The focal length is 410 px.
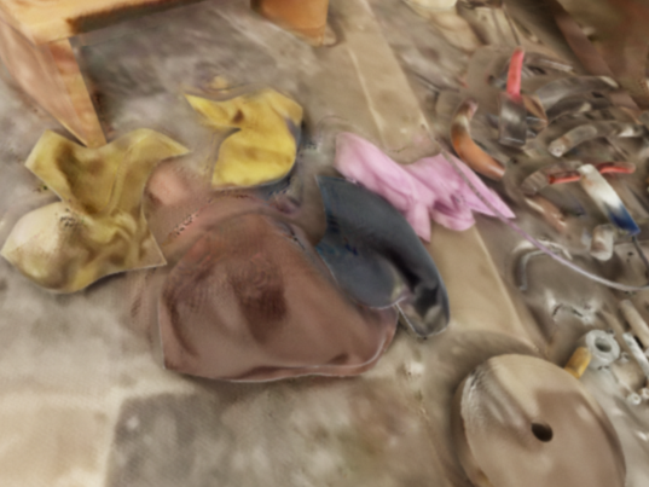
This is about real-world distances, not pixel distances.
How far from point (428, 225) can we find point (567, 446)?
205 mm

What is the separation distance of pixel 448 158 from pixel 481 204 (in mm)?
58

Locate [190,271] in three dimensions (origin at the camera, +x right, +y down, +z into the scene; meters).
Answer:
(-0.099, 0.021, 0.306)

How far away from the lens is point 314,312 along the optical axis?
269 mm

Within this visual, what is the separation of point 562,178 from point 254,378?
387mm

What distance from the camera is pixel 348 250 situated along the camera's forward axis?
309 millimetres

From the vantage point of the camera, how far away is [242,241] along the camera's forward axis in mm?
329

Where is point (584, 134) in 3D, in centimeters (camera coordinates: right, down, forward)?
(32.8, -13.6, 52.2)

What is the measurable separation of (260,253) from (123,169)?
163 millimetres

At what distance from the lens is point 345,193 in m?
0.378

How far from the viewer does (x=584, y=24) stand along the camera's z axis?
637 millimetres

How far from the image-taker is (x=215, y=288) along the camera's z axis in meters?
0.291

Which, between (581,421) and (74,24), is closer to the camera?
(581,421)

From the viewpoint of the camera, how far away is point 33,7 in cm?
33.0

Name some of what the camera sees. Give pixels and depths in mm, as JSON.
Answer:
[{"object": "round plate", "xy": [516, 389], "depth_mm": 275}, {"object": "brown rag", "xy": [230, 278], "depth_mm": 296}, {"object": "yellow rag", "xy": [277, 140], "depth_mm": 409}]

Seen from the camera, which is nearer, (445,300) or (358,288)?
(358,288)

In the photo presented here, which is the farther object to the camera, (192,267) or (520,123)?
(520,123)

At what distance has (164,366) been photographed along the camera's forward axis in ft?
0.887
